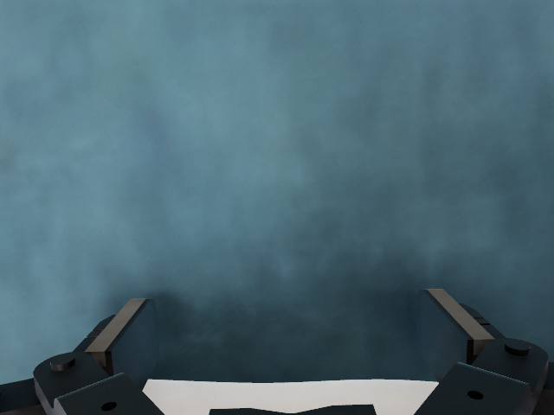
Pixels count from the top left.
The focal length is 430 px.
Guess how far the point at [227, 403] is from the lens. 12.1 cm
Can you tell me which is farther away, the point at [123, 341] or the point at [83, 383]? The point at [123, 341]
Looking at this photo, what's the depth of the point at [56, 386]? 8.9 cm
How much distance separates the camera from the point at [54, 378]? 9.2 cm
